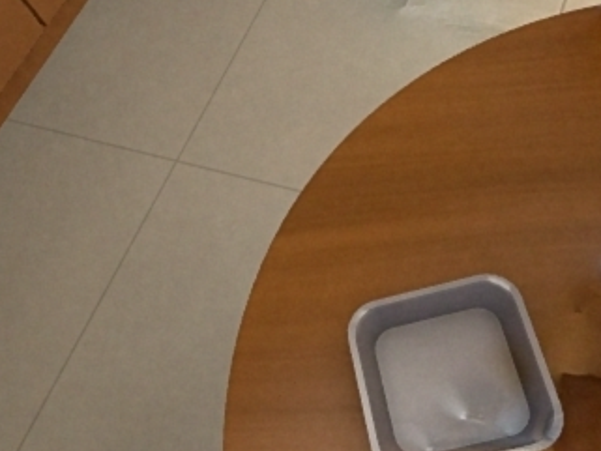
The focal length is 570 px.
The distance from the camera to point x=73, y=399 is 122 centimetres.
With point x=427, y=304 set to zero depth, point x=251, y=47 sits at 126 centimetres.
By my estimate, point x=244, y=34 is 163 centimetres from the camera.
The actual distance between point x=244, y=34 and the grey plastic container near x=454, y=356 is close to 145 centimetres.
The estimated depth of the grey plastic container near x=454, y=356 from the camera is 33 centimetres.
Point x=358, y=58 is farther from the camera than point x=433, y=392 by 117 centimetres.
Seen from the camera, point x=450, y=438 lies at a depth of 31 centimetres.
The direct distance between point x=358, y=58 and point x=427, y=304 works out to 125 centimetres.
